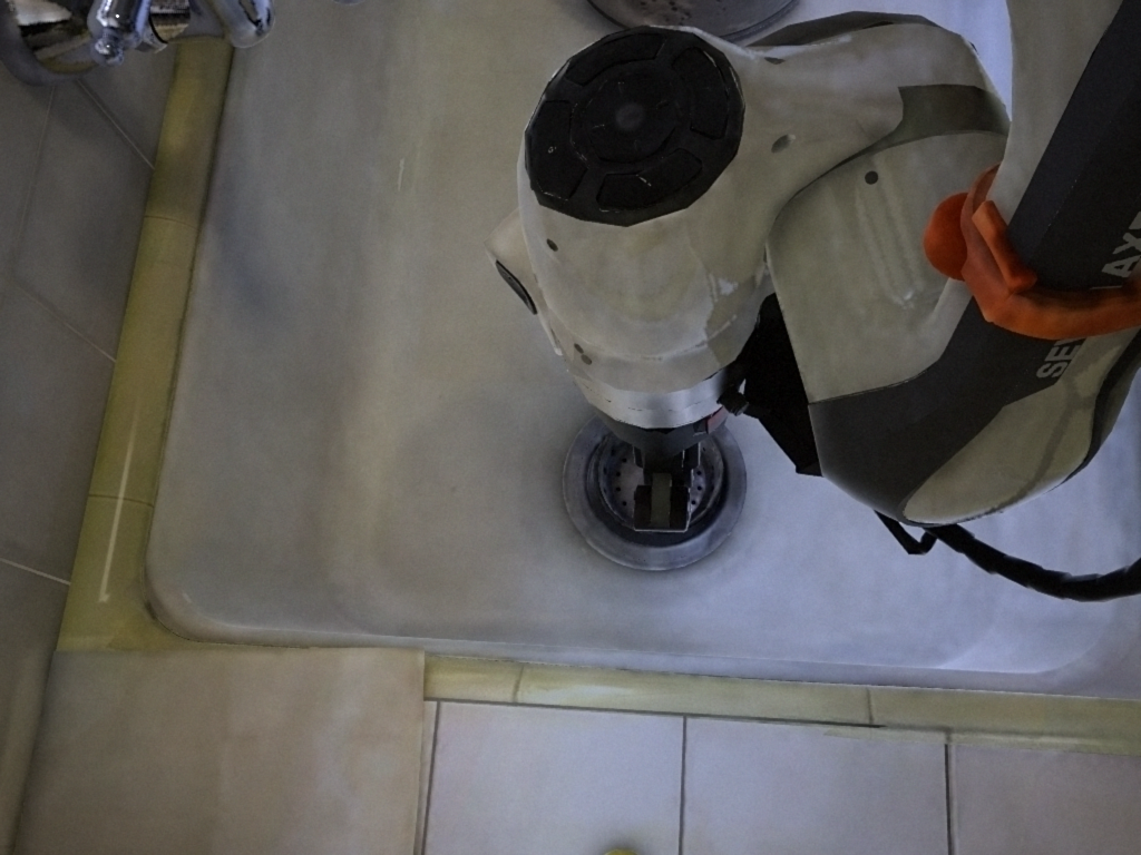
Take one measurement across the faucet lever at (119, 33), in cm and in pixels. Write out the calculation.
Physical size ≈ 1.8 cm
Edge pixels: (91, 33), (144, 33)
Apparent size = 144 − 91 = 53 px
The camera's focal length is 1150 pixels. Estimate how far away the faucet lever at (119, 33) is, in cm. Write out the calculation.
Depth = focal length × physical size / apparent size = 1150 × 1.8 / 53 = 39.1 cm
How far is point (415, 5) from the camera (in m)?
0.83
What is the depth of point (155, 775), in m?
0.51
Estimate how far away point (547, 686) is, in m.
0.51
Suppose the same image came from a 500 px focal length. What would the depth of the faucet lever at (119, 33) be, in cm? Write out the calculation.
Depth = focal length × physical size / apparent size = 500 × 1.8 / 53 = 17.0 cm
